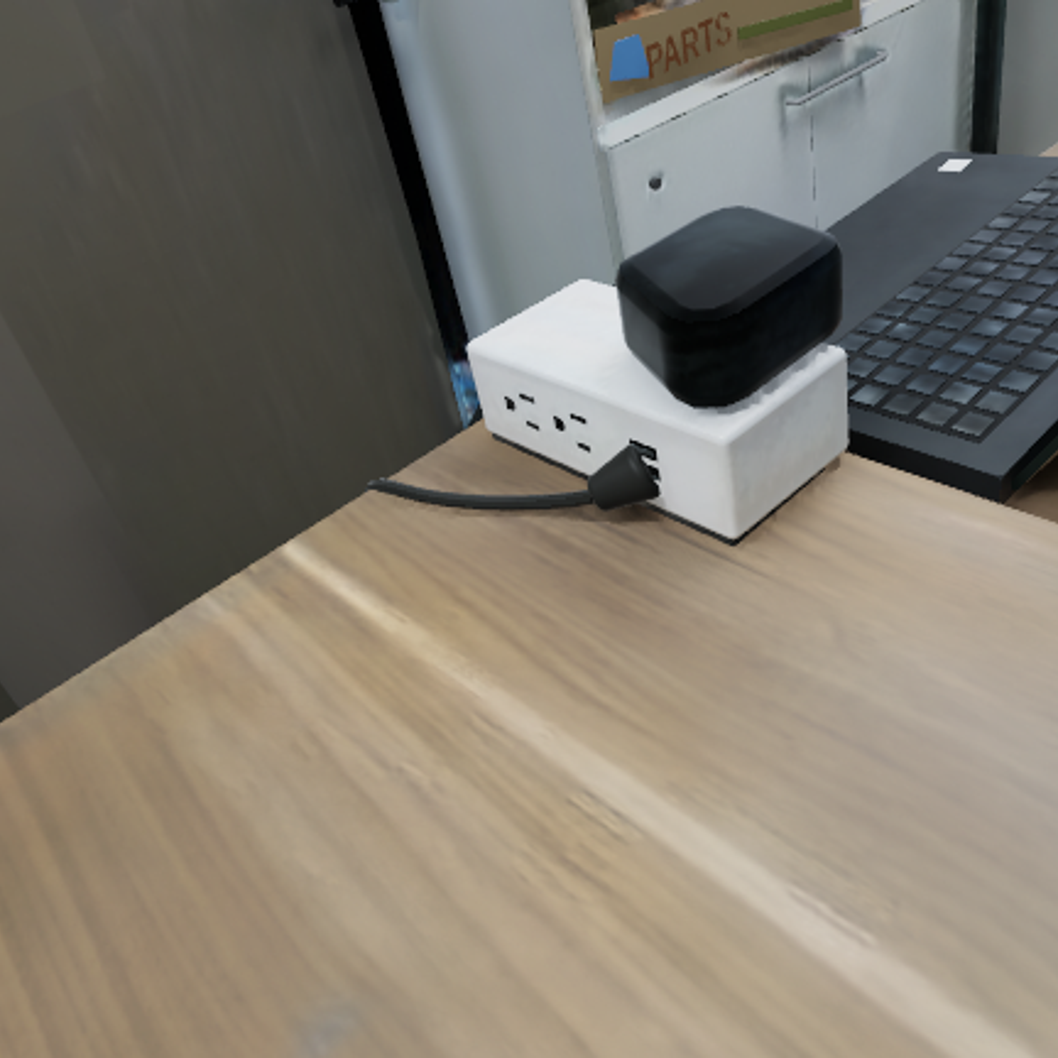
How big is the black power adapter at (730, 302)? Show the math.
Actual span ≈ 8.0 cm
Edges: (635, 357), (837, 241)
Span in the image = sqrt((837 - 635)^2 + (357 - 241)^2) = 233 px
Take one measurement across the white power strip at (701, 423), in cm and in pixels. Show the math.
Actual span ≈ 15.3 cm
Edges: (470, 362), (834, 459)
Span in the image = sqrt((834 - 470)^2 + (459 - 362)^2) = 377 px
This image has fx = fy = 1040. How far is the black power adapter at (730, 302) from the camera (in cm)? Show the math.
Depth = focal length * actual span / span in the image = 1040 * 8.0 / 233 = 35.7 cm
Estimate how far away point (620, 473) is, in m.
0.377
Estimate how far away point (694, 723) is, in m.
0.311
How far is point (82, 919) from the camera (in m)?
0.296
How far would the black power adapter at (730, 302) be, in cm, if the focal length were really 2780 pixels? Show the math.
Depth = focal length * actual span / span in the image = 2780 * 8.0 / 233 = 95.5 cm
